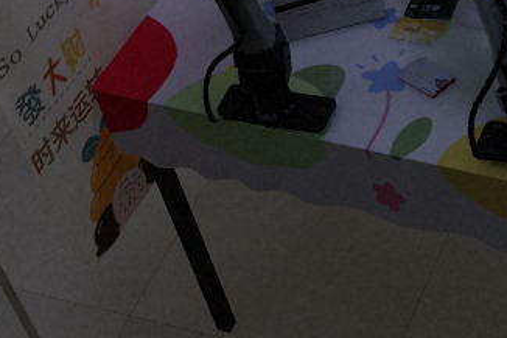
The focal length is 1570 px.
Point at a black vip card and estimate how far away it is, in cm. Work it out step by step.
Pixel: (448, 5)
Edge pixels: (407, 5), (454, 9)
Size in pixels = √((454 − 407)² + (9 − 5)²) = 47 px
Actual size ≈ 8.4 cm
Depth = focal length × actual size ÷ size in pixels = 1570 × 8.4 ÷ 47 = 280.6 cm
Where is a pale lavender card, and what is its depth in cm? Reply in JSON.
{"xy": [430, 78], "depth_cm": 259.3}
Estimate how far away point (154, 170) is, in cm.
297.6
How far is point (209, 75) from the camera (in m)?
2.614
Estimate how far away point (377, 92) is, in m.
2.612
